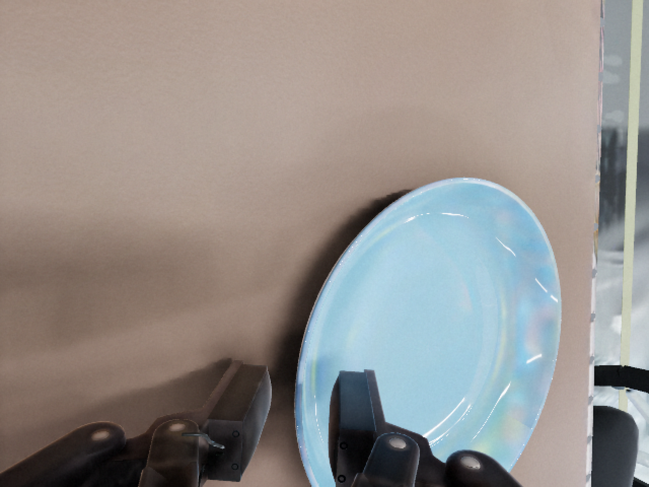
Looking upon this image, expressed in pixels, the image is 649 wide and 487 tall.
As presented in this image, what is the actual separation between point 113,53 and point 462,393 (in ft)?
0.846

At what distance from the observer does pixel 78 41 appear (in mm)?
138

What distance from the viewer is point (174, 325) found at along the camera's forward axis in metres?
0.165

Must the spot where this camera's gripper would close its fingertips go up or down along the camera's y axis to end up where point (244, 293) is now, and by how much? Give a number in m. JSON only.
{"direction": "up", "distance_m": 0.039}

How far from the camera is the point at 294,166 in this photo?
185mm

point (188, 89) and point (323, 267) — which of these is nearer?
point (188, 89)

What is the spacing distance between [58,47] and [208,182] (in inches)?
2.61

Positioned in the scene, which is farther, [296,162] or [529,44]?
[529,44]

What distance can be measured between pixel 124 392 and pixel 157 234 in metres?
0.063

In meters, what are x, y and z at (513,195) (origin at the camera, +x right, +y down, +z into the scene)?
(0.105, -0.027, 0.223)

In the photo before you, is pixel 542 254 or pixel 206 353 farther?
pixel 542 254

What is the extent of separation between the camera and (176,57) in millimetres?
155

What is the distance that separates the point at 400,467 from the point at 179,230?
0.117m

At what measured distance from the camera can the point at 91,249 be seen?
0.147 metres

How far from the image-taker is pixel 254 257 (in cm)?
18.0

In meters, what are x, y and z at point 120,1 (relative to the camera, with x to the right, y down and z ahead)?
(-0.073, -0.087, 0.143)

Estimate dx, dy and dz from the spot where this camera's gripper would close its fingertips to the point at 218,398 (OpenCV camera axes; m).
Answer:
(-0.027, -0.008, -0.033)

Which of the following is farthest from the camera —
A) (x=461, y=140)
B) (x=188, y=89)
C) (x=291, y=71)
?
(x=461, y=140)

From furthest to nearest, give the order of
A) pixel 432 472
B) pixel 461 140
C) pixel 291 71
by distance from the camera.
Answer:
1. pixel 461 140
2. pixel 291 71
3. pixel 432 472

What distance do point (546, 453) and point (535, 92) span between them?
0.283m

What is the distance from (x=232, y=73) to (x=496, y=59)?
0.567 feet

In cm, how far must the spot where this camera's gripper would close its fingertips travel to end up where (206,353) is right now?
4.4

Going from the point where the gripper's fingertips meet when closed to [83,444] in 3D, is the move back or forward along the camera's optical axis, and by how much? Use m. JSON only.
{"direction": "back", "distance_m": 0.068}

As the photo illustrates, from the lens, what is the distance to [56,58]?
5.33 inches

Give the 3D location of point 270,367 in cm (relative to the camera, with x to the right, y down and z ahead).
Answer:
(-2.6, 5.9, 18.9)

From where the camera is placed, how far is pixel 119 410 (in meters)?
0.157

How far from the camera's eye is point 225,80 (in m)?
0.165
